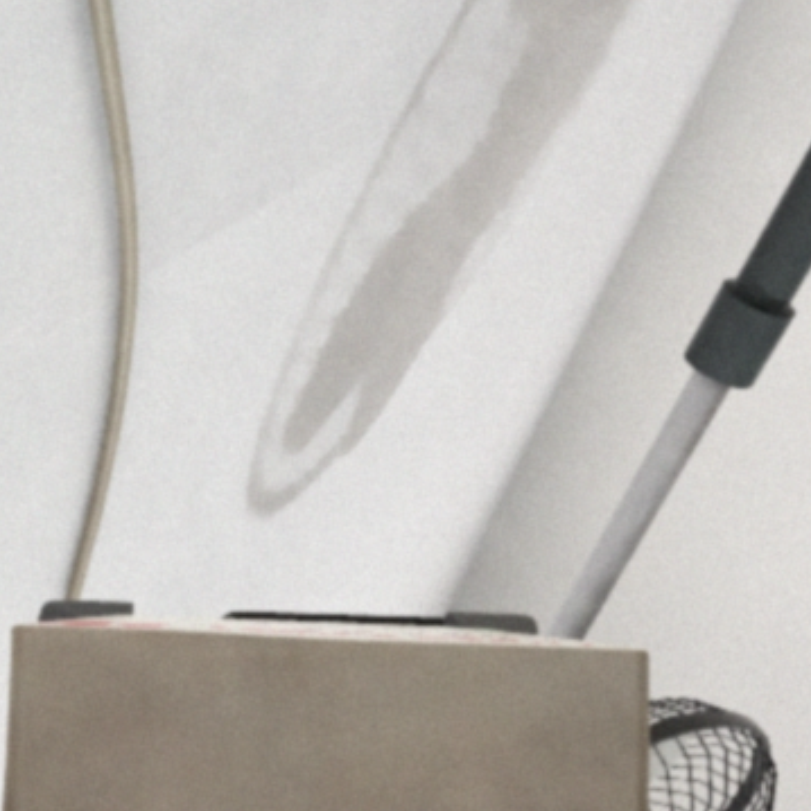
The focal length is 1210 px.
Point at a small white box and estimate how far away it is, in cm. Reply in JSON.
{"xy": [84, 780], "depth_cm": 12.2}
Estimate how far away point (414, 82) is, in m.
0.70
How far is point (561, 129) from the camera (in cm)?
111.8
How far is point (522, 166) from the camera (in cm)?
105.7
